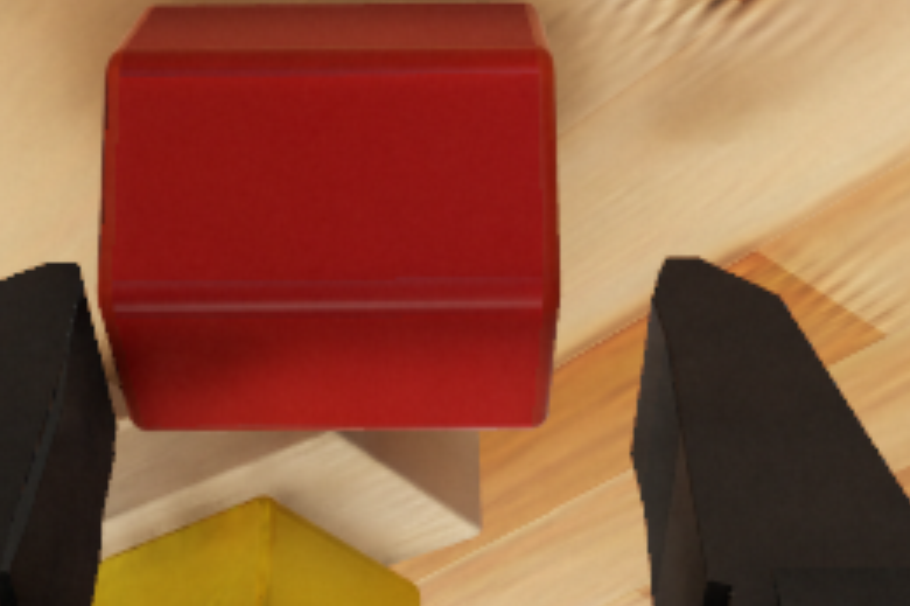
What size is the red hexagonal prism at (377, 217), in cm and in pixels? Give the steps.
Actual size ≈ 4.0 cm
Opposite edges: (98, 217), (560, 217)
Size in the image = 560 - 98 = 462 px
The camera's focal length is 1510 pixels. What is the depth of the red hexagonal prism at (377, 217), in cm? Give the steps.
Distance from the camera = focal length × actual size / size in the image = 1510 × 4.0 / 462 = 13.1 cm
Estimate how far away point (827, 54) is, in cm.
16.2
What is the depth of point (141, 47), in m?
0.138
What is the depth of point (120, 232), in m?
0.132
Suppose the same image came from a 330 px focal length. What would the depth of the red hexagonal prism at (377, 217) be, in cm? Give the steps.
Distance from the camera = focal length × actual size / size in the image = 330 × 4.0 / 462 = 2.9 cm
